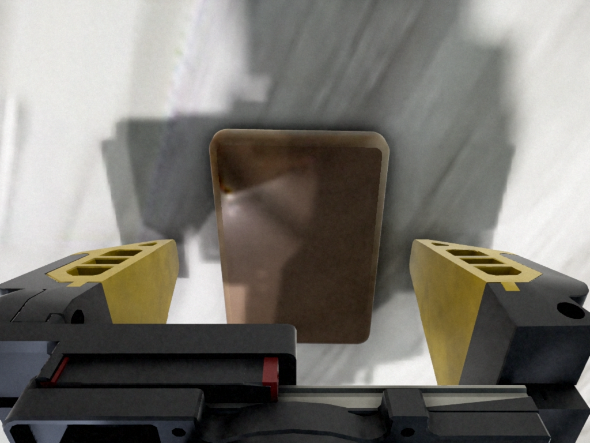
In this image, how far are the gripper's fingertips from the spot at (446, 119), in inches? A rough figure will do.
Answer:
approximately 3 inches
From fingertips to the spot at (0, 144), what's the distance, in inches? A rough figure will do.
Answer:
approximately 5 inches
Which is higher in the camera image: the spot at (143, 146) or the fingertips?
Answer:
the spot at (143, 146)
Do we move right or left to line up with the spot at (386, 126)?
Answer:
right
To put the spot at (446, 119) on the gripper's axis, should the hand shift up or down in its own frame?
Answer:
up
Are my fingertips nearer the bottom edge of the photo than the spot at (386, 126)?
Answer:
yes
